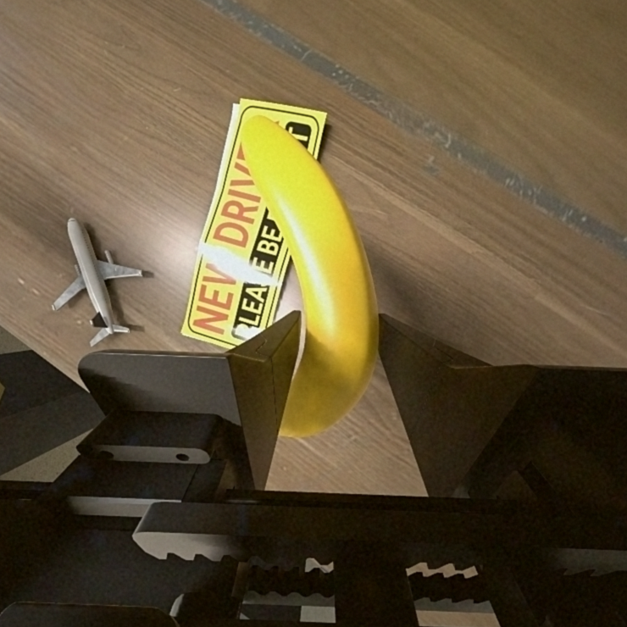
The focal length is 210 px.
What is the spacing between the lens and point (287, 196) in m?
0.086

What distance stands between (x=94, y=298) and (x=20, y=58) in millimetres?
312

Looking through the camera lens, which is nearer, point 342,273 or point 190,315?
point 342,273

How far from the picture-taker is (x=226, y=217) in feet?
0.775

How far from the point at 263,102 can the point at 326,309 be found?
0.269m

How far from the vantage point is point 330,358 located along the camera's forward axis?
89mm

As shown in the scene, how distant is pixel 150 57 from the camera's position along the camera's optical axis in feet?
0.804

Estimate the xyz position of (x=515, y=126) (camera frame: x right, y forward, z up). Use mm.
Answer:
(207, 215, 191)

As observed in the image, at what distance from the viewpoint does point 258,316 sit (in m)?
0.238

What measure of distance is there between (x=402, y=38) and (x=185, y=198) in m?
0.288

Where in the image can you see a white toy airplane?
(93, 270)

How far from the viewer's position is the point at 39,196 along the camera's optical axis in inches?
10.28

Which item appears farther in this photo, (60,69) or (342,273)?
(60,69)

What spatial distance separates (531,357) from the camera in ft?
0.719

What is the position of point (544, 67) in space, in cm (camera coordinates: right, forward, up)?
(23.2, 21.2, 24.7)

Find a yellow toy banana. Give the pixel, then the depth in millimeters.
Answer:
[313, 410], 95 millimeters

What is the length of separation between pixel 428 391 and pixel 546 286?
10.23 inches

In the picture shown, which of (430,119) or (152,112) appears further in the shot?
(152,112)

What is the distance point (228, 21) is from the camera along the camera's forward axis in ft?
0.776
